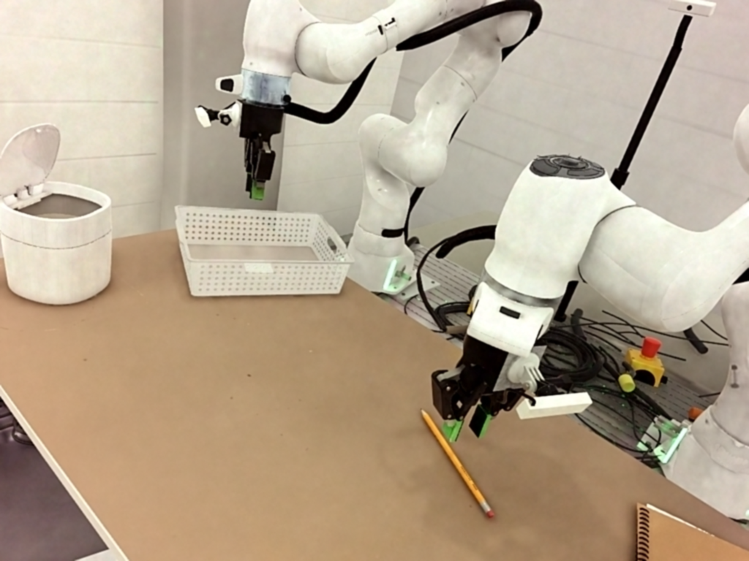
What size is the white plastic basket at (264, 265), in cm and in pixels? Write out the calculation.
True size ≈ 29.9 cm
Opposite edges: (180, 251), (348, 251)
Apparent size = 348 - 180 = 168 px
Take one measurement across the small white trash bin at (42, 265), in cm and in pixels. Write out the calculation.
True size ≈ 26.0 cm
Opposite edges: (55, 126), (55, 304)
Apparent size = 304 - 126 = 178 px
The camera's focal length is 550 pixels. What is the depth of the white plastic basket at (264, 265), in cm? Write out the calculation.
Distance = focal length * true size / apparent size = 550 * 29.9 / 168 = 97.9 cm
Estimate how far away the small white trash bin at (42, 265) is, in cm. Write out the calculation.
Distance = focal length * true size / apparent size = 550 * 26.0 / 178 = 80.3 cm
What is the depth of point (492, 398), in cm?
66.4
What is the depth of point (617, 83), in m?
2.38
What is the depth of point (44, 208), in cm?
86.5
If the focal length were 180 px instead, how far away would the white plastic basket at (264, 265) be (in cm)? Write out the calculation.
Distance = focal length * true size / apparent size = 180 * 29.9 / 168 = 32.0 cm
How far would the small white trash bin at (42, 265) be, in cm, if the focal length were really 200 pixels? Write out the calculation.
Distance = focal length * true size / apparent size = 200 * 26.0 / 178 = 29.2 cm
